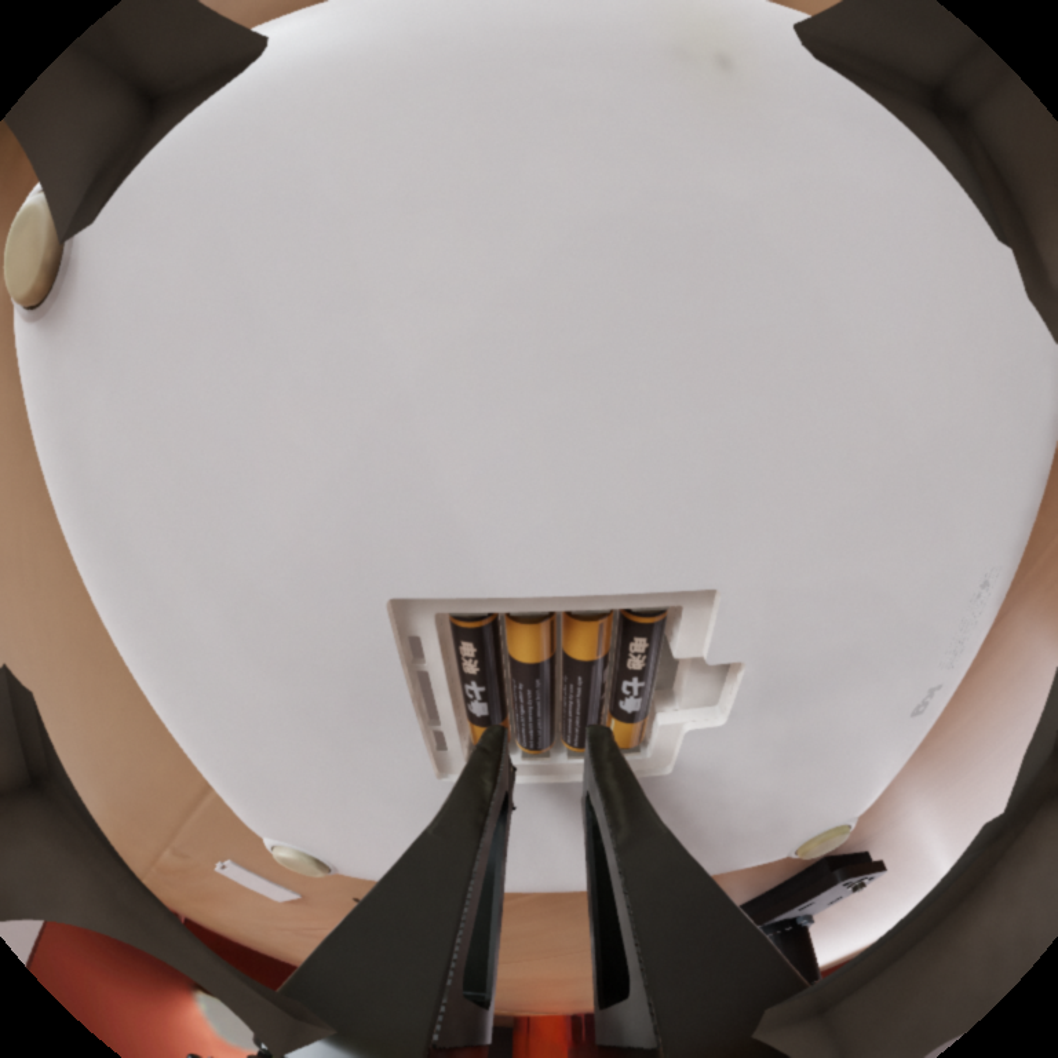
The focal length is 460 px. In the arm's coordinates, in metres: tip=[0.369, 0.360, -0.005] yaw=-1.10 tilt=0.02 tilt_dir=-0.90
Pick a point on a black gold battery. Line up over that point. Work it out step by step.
Black gold battery: pixel (635, 690)
Where the gripper would land: (546, 724)
Offset right in the picture ≈ 0.019 m
Offset up in the picture ≈ 0.011 m
Picture right, in the arm's axes = (cos(yaw), sin(yaw)) = (cos(-1.10), sin(-1.10)) = (0.454, -0.891)
Picture up, in the arm's axes = (-sin(yaw), cos(yaw)) = (0.891, 0.454)
Move = offset right * picture right + offset up * picture up = 0.019 * (0.454, -0.891) + 0.011 * (0.891, 0.454) = (0.018, -0.012) m
Goal = tip + move = (0.369, 0.360) + (0.018, -0.012) = (0.387, 0.348) m
Distance to move = sqrt(0.018^2 + (-0.012)^2) = 0.022 m
Lined up before the move (within 0.02 m)? 0.022 >= 0.02, so no
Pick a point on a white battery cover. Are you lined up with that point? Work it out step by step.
White battery cover: pixel (255, 883)
Where the gripper would land: (546, 724)
Offset right in the picture ≈ -0.216 m
Offset up in the picture ≈ -0.254 m
Picture right, in the arm's axes = (cos(yaw), sin(yaw)) = (cos(-1.10), sin(-1.10)) = (0.454, -0.891)
Picture up, in the arm's axes = (-sin(yaw), cos(yaw)) = (0.891, 0.454)
Move = offset right * picture right + offset up * picture up = -0.216 * (0.454, -0.891) + (-0.254) * (0.891, 0.454) = (-0.324, 0.077) m
Goal = tip + move = (0.369, 0.360) + (-0.324, 0.077) = (0.045, 0.437) m
Distance to move = sqrt((-0.324)^2 + 0.077^2) = 0.333 m
Lined up (within 0.02 m)? 0.333 >= 0.02, so no
